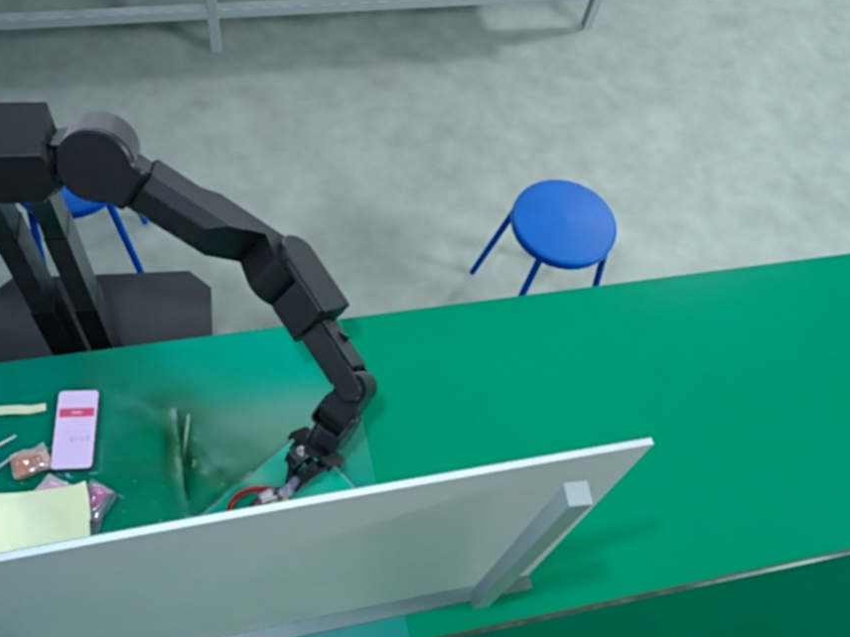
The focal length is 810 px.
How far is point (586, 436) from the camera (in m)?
1.671
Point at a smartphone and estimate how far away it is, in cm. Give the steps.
Position in the image: (79, 433)
Edges: (53, 428), (97, 432)
Size in the image = sqrt((97 - 53)^2 + (432 - 428)^2) = 44 px
True size: about 8.1 cm
Distance from the camera = focal length * true size / size in the image = 810 * 8.1 / 44 = 149.1 cm
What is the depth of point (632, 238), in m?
2.904
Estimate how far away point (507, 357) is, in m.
1.738
